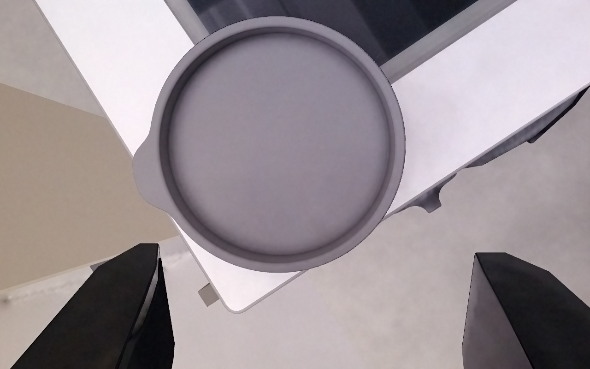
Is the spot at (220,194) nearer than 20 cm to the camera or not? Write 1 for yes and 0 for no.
1
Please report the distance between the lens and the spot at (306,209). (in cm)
Roughly 15.5 cm.
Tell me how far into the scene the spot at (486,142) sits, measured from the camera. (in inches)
Depth: 8.9 in.
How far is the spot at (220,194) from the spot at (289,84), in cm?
Around 3.5 cm.
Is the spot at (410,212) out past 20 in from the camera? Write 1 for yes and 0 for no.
1
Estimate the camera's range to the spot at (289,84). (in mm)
Somewhere near 151 mm.
